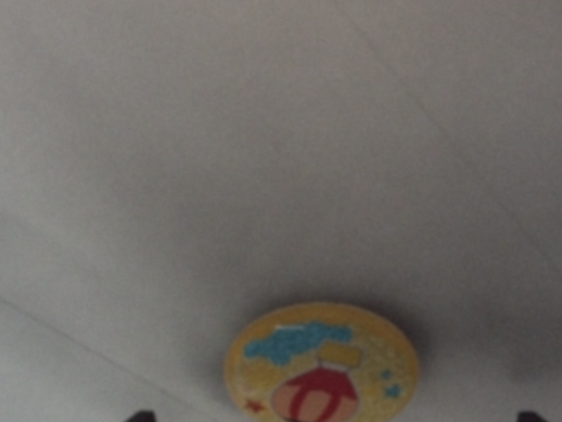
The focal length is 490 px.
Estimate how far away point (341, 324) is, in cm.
9.9
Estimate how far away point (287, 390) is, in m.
0.108
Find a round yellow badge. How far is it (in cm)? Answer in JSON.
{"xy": [293, 367], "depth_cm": 10.4}
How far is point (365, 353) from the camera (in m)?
0.103
